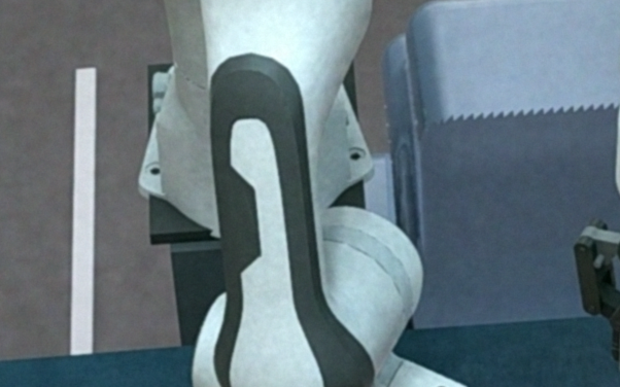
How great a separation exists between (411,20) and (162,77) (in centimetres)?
23.4

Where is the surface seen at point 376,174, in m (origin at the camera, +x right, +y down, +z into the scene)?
(0.064, -0.018, 3.007)

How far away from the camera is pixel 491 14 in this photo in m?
2.576

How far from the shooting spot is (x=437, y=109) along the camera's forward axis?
8.198 feet

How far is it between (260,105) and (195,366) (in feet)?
0.852

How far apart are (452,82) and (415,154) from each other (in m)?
0.084

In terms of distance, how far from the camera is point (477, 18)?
8.445ft

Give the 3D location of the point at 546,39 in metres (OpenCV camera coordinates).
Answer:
(0.193, -0.126, 2.549)

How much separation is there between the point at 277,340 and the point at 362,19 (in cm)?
20.5

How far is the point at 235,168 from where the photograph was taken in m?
1.902

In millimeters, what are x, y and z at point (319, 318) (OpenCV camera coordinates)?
(6, 77, 1923)

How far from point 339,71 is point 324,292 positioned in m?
0.138

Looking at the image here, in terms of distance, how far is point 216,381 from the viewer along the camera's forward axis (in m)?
2.068

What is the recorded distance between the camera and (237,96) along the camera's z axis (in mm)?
1885

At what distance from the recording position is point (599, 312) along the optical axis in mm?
1920

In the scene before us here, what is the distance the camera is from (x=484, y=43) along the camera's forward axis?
2550 millimetres

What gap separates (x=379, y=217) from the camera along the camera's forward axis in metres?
2.037
